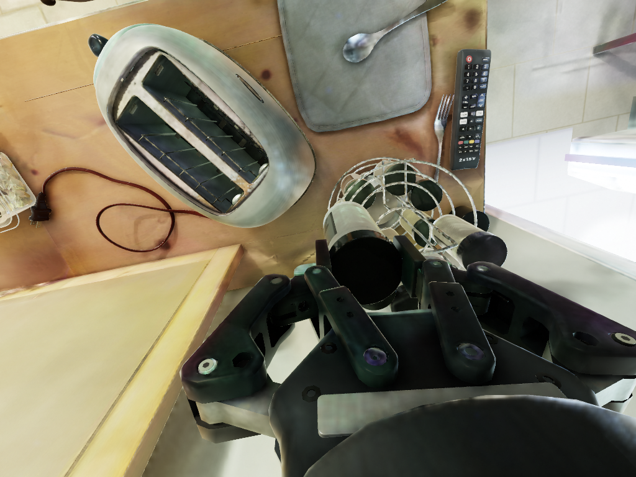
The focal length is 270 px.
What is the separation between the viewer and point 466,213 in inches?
18.37

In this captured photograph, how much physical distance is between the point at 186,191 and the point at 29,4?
1579 millimetres

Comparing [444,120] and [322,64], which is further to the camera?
[444,120]

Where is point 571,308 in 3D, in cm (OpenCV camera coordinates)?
(8.7, 2.4, 9.3)

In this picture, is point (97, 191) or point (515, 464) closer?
point (515, 464)

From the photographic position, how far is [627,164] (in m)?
1.05

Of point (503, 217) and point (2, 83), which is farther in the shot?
point (503, 217)

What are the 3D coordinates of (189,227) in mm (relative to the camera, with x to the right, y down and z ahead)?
(-243, -22, 514)

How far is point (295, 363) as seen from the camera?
1.212ft

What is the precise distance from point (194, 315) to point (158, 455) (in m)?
0.14

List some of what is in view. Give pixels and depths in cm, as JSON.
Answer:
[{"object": "black remote control", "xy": [476, 88], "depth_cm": 41.1}, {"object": "silver spoon", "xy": [363, 41], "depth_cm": 39.9}, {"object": "wire rack", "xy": [394, 208], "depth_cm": 32.2}, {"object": "silver toaster", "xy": [164, 84], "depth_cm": 31.7}]

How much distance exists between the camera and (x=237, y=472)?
0.26m

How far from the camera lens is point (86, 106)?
436mm

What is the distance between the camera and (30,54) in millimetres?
410

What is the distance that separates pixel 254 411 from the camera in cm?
7.4

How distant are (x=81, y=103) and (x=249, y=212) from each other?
37.3 cm

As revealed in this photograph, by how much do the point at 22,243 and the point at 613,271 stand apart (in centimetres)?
102.3

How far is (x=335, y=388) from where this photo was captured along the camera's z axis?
71mm
